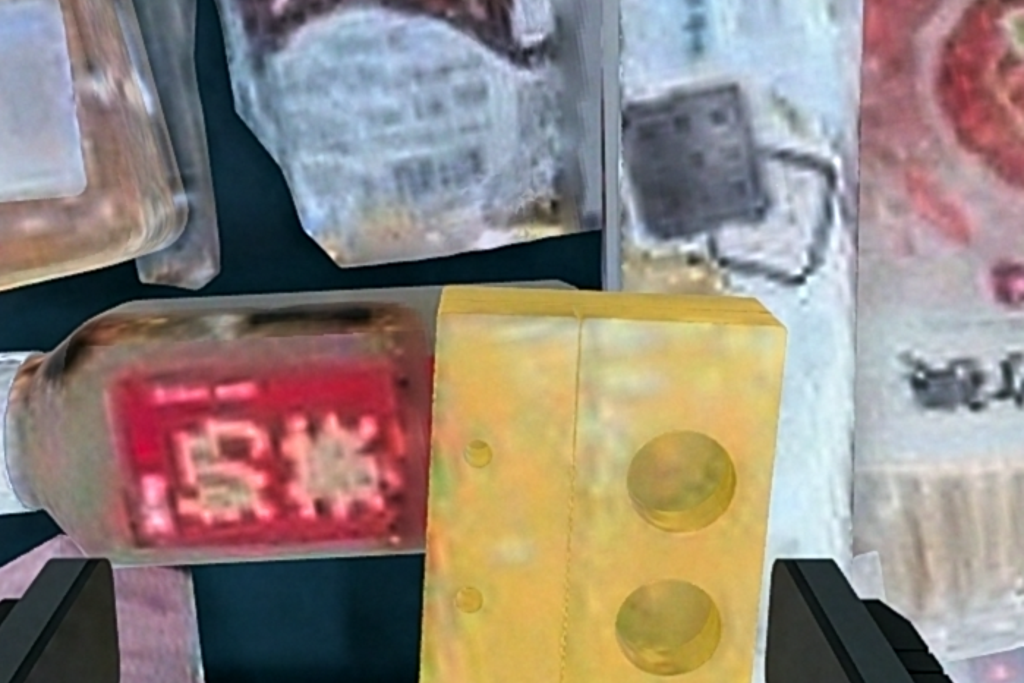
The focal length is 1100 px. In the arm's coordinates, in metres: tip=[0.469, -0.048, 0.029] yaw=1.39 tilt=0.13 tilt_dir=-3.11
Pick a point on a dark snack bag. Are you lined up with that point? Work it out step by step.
Dark snack bag: pixel (391, 109)
Going straight down, the gripper lands at: (458, 449)
Error right in the image: about -0.019 m
Error up in the image: about 0.069 m
Image right, in the arm's axes = (cos(yaw), sin(yaw)) = (cos(1.39), sin(1.39)) = (0.180, 0.984)
Image up, in the arm's axes = (-sin(yaw), cos(yaw)) = (-0.984, 0.180)
Move = error right * image right + error up * image up = -0.019 * (0.180, 0.984) + 0.069 * (-0.984, 0.180) = (-0.071, -0.006) m
Goal = tip + move = (0.469, -0.048) + (-0.071, -0.006) = (0.398, -0.054) m
Length of the move = sqrt((-0.071)^2 + (-0.006)^2) = 0.071 m
Lined up (within 0.02 m)? 0.071 >= 0.02, so no
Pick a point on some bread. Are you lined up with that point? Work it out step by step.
Bread: pixel (2, 129)
Going straight down, the gripper lands at: (458, 449)
Error right in the image: about -0.103 m
Error up in the image: about 0.063 m
Image right, in the arm's axes = (cos(yaw), sin(yaw)) = (cos(1.39), sin(1.39)) = (0.180, 0.984)
Image up, in the arm's axes = (-sin(yaw), cos(yaw)) = (-0.984, 0.180)
Move = error right * image right + error up * image up = -0.103 * (0.180, 0.984) + 0.063 * (-0.984, 0.180) = (-0.081, -0.090) m
Goal = tip + move = (0.469, -0.048) + (-0.081, -0.090) = (0.388, -0.138) m
Length of the move = sqrt((-0.081)^2 + (-0.090)^2) = 0.121 m
Lined up (within 0.02 m)? 0.121 >= 0.02, so no
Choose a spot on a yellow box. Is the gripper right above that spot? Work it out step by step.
Yellow box: pixel (563, 565)
Going straight down, the gripper lands at: (458, 449)
Error right in the image: about 0.021 m
Error up in the image: about -0.025 m
Image right, in the arm's axes = (cos(yaw), sin(yaw)) = (cos(1.39), sin(1.39)) = (0.180, 0.984)
Image up, in the arm's axes = (-sin(yaw), cos(yaw)) = (-0.984, 0.180)
Move = error right * image right + error up * image up = 0.021 * (0.180, 0.984) + (-0.025) * (-0.984, 0.180) = (0.028, 0.016) m
Goal = tip + move = (0.469, -0.048) + (0.028, 0.016) = (0.497, -0.032) m
Length of the move = sqrt(0.028^2 + 0.016^2) = 0.032 m
Lined up (within 0.02 m)? 0.032 >= 0.02, so no
